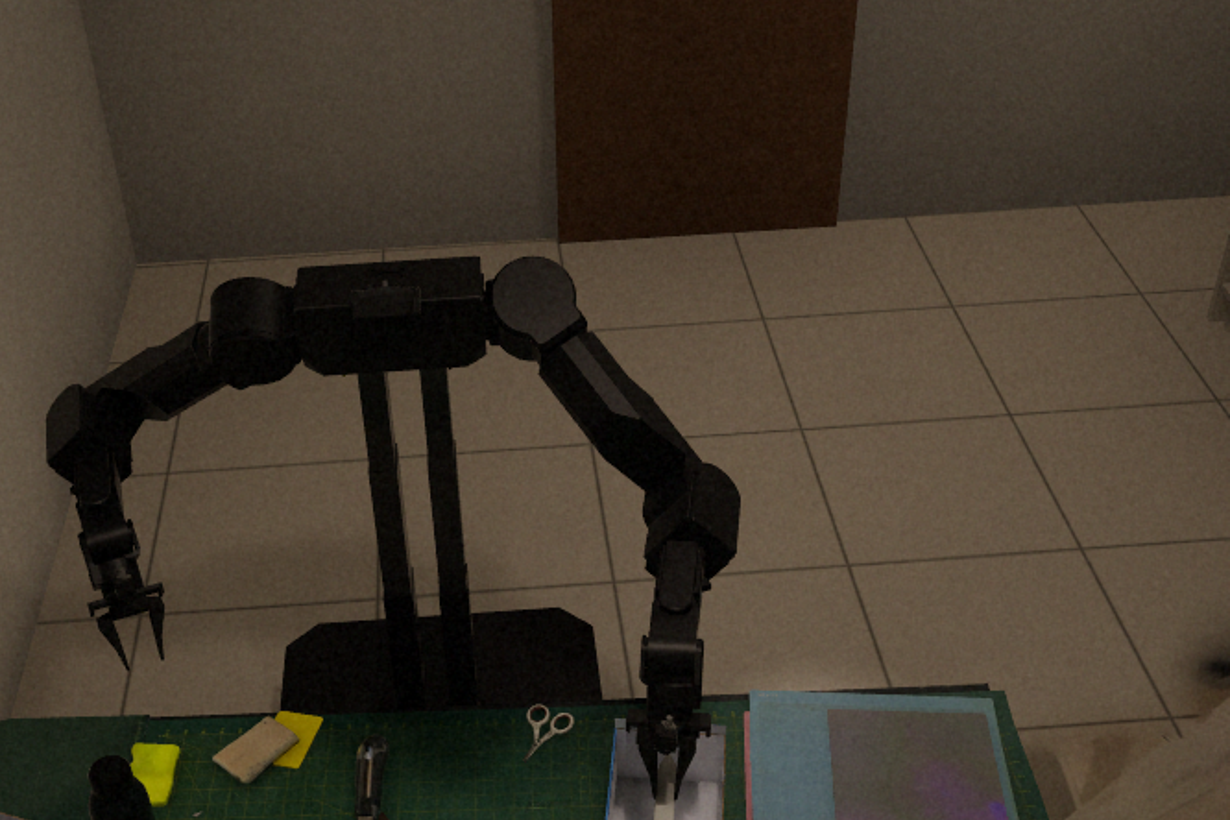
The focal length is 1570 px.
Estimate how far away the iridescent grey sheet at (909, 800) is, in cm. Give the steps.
Physical size ~ 21.7 cm
Edges: (834, 800), (1004, 800)
Apparent size = 1004 - 834 = 170 px
Distance = focal length * physical size / apparent size = 1570 * 21.7 / 170 = 200.4 cm
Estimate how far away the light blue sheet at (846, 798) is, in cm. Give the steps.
Physical size ~ 33.7 cm
Edges: (751, 795), (1015, 804)
Apparent size = sqrt((1015 - 751)**2 + (804 - 795)**2) = 264 px
Distance = focal length * physical size / apparent size = 1570 * 33.7 / 264 = 200.4 cm
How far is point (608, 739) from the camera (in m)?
2.142
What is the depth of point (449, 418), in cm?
242.4
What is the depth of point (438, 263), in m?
2.218
